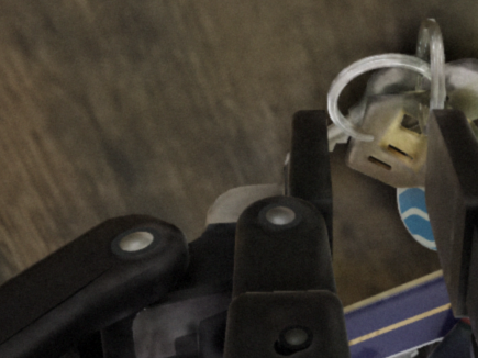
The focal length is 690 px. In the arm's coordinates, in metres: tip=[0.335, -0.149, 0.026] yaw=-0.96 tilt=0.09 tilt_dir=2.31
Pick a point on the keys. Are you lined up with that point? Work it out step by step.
Keys: at (413, 97)
Spot straight below the gripper: (380, 77)
Offset right in the picture ≈ 0.009 m
Offset up in the picture ≈ -0.004 m
Picture right, in the arm's axes = (cos(yaw), sin(yaw)) = (cos(-0.96), sin(-0.96)) = (0.574, -0.819)
Picture up, in the arm's axes = (-sin(yaw), cos(yaw)) = (0.819, 0.574)
Move = offset right * picture right + offset up * picture up = 0.009 * (0.574, -0.819) + (-0.004) * (0.819, 0.574) = (0.002, -0.010) m
New position = tip + move = (0.335, -0.149) + (0.002, -0.010) = (0.337, -0.159) m
Distance to move = sqrt(0.002^2 + (-0.010)^2) = 0.010 m
Lined up (within 0.02 m)? 0.010 < 0.02, so yes
